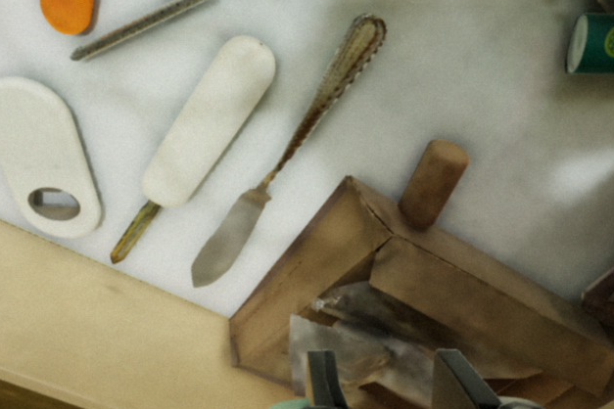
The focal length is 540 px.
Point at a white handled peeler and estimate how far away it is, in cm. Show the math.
Position in the image: (236, 98)
Opposite edges: (164, 138), (210, 168)
Size in pixels = √((210 - 164)² + (168 - 138)²) = 55 px
True size ≈ 2.9 cm
Distance from the camera = focal length × true size / size in pixels = 540 × 2.9 / 55 = 28.5 cm
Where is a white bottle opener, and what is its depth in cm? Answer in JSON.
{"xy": [32, 113], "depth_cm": 28.4}
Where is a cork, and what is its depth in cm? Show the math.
Position in the image: (419, 209)
Opposite edges: (412, 224), (453, 142)
Size in pixels = √((453 - 412)² + (224 - 142)²) = 92 px
True size ≈ 4.9 cm
Distance from the camera = focal length × true size / size in pixels = 540 × 4.9 / 92 = 28.8 cm
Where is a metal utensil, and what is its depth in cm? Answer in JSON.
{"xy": [361, 39], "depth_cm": 25.9}
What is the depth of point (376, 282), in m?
0.288
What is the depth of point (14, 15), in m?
0.263
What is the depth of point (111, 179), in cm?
32.2
